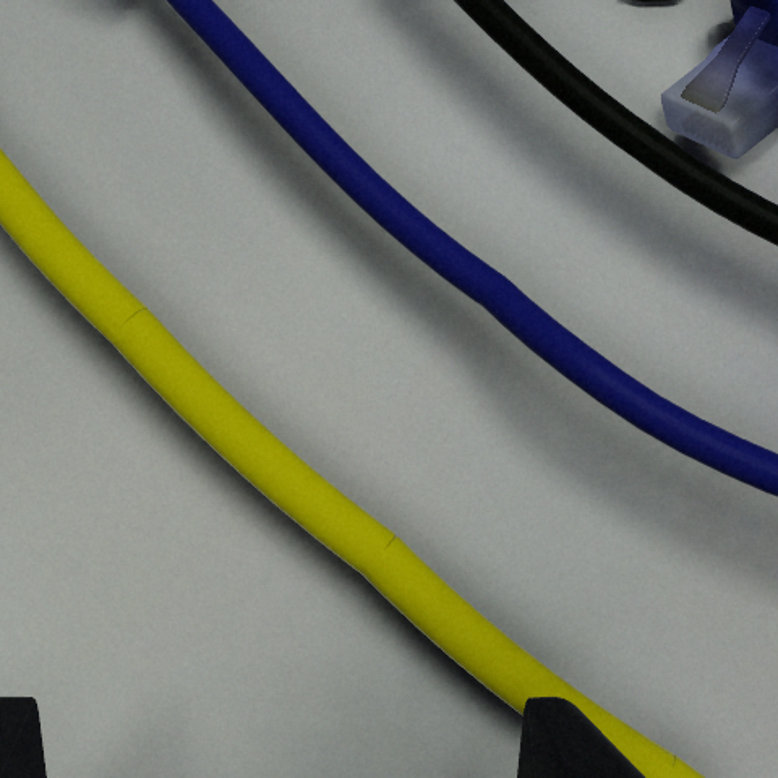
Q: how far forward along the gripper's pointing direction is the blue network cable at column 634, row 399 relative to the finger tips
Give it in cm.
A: around 5.2cm
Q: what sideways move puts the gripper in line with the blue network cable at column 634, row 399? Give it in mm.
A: 36mm to the right
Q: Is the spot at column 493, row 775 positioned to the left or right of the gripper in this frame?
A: right
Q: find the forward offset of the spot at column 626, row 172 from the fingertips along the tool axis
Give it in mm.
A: around 92mm
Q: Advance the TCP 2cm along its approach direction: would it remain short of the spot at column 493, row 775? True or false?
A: true
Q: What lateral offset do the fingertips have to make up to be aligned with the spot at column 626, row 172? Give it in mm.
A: 43mm to the right
